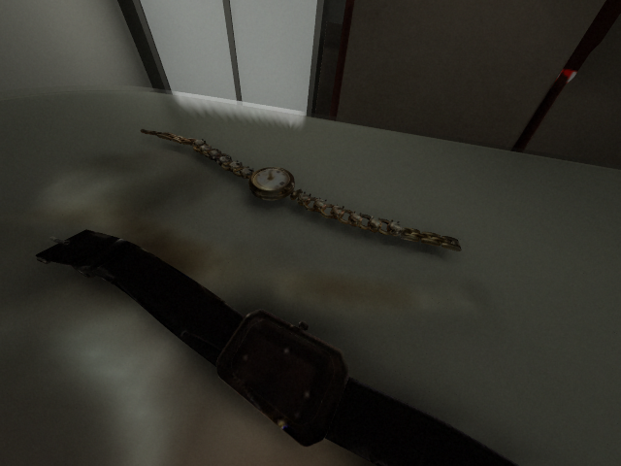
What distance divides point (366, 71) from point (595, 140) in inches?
21.68

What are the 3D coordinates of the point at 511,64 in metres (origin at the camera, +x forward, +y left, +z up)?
(0.357, -0.388, 0.324)

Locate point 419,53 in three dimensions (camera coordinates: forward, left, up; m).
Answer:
(0.352, -0.207, 0.340)

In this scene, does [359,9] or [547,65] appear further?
[547,65]

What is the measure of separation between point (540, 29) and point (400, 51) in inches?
9.59

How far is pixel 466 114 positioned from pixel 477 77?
62 millimetres

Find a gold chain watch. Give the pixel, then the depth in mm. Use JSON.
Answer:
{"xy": [259, 184], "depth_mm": 90}

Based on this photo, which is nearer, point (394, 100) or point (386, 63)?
point (386, 63)

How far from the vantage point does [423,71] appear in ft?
1.198

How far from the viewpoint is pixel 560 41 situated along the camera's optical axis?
1.114ft

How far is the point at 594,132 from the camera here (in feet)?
1.363

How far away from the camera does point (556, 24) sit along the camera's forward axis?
0.328 metres

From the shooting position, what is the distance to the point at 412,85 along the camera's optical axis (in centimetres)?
37.7

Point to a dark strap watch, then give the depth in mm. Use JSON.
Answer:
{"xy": [256, 350], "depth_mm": 44}

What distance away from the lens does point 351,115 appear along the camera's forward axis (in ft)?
1.340

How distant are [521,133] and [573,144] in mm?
116

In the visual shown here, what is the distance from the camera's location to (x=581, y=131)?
41.5cm

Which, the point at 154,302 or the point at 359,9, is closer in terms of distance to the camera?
the point at 154,302

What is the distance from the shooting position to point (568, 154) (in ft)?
1.428
